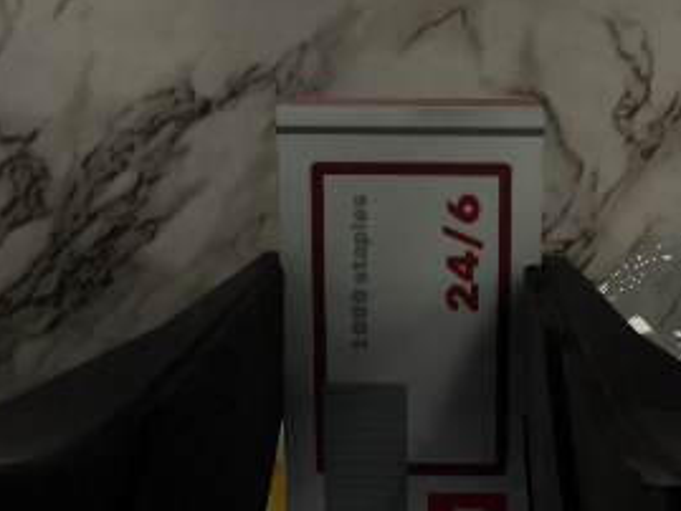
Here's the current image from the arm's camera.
Question: Guess how far the surface at (656, 6) is from the lens.
Options: 9 inches | 3 inches | 5 inches | 17 inches
Answer: 9 inches

Question: Guess how far the surface at (178, 130) is from the lens.
Options: 9 inches | 6 inches | 14 inches | 21 inches
Answer: 9 inches

Question: Guess how far the surface at (213, 130) is from the lens.
Options: 16 inches | 27 inches | 47 inches | 9 inches
Answer: 9 inches

